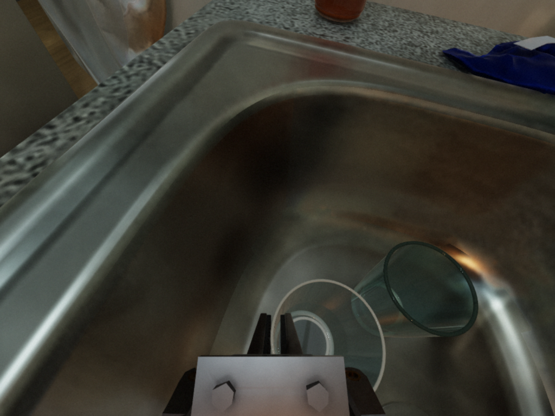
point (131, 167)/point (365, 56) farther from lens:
point (365, 56)
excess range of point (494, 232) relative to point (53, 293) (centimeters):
17.6
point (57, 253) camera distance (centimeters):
9.4
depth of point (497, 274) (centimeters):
26.9
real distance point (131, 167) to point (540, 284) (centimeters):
38.2
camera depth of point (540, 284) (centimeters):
24.4
